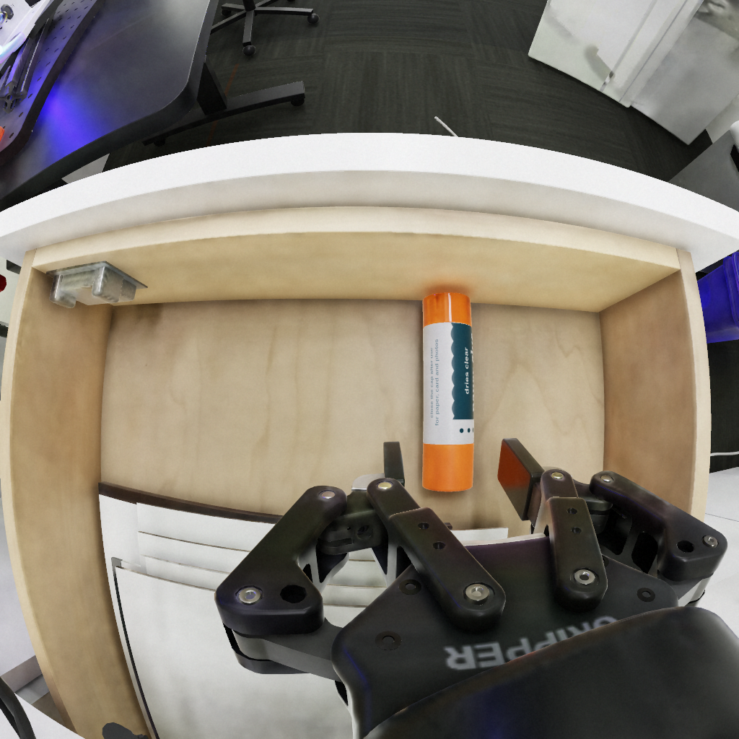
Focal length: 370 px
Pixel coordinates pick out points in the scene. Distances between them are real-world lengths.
line length point (180,530) to point (425,242): 205 mm
the office chair at (259,7) camera depth: 1038 mm
range to point (180,530): 187 mm
viewer distance to the glue stick at (455,391): 181 mm
point (425,242) depth value: 141 mm
